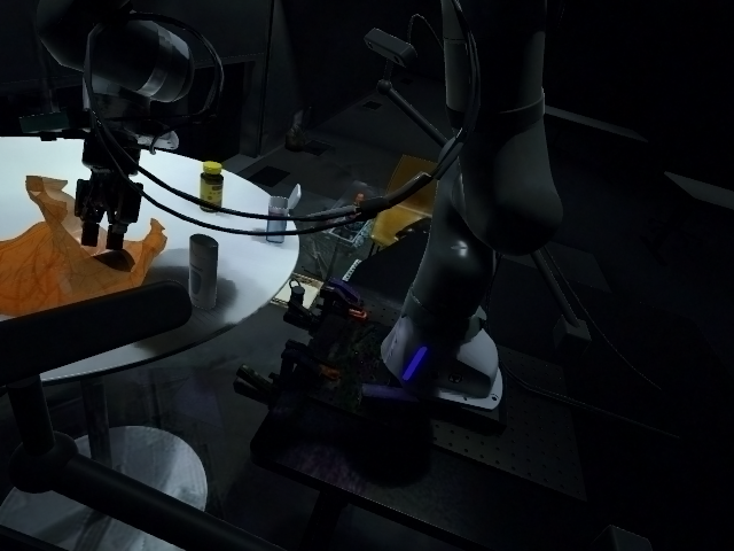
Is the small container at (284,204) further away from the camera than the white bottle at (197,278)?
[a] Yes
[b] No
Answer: a
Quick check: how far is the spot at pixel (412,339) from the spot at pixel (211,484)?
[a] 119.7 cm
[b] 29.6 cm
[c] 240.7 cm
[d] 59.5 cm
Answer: a
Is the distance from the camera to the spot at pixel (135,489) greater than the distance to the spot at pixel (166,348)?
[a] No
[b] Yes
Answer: a
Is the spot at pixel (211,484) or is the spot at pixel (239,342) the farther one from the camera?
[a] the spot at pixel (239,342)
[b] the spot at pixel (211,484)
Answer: a
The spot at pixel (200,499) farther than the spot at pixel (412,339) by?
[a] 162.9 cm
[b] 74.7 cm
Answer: b
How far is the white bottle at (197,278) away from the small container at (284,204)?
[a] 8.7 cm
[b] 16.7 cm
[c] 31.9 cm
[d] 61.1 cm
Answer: c
